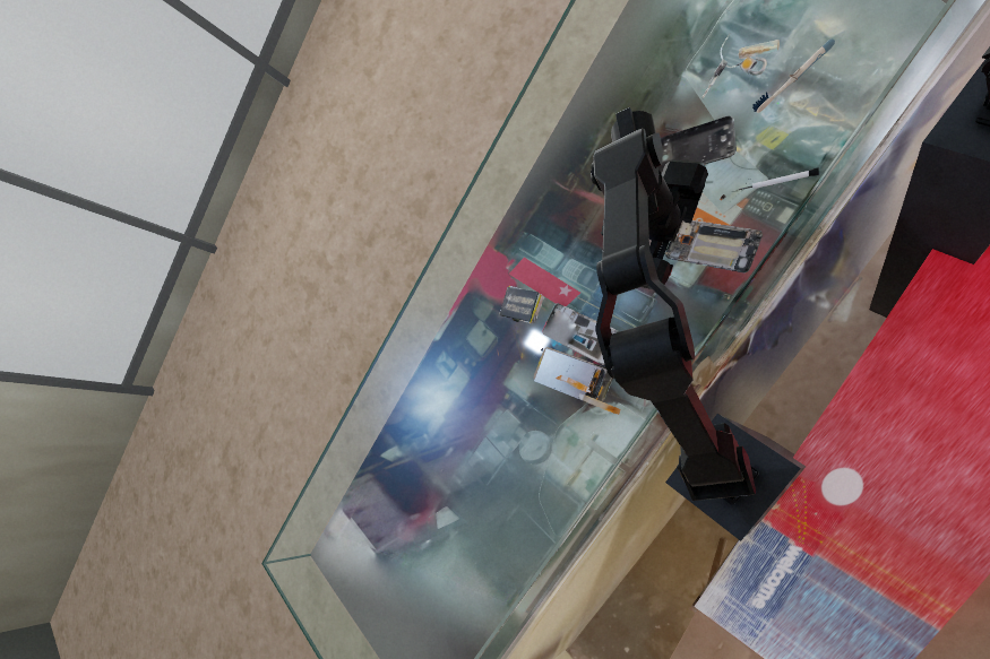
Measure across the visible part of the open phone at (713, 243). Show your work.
Physical size: about 7.1 cm
Edge pixels: (709, 266), (717, 223)
Size in the image = sqrt((717 - 709)^2 + (266 - 223)^2) = 44 px
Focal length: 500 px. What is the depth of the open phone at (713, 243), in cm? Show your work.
Distance from the camera = focal length * physical size / size in the image = 500 * 7.1 / 44 = 80.7 cm
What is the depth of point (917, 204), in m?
0.828
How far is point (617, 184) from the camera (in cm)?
55.1
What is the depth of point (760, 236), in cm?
77.6
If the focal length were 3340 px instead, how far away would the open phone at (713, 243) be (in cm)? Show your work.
Distance from the camera = focal length * physical size / size in the image = 3340 * 7.1 / 44 = 539.0 cm
